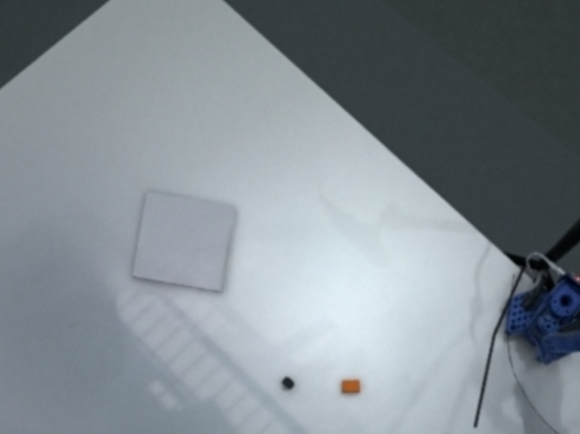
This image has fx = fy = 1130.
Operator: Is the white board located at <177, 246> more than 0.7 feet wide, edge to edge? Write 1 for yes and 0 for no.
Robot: 0
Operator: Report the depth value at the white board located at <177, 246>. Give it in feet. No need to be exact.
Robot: 5 feet
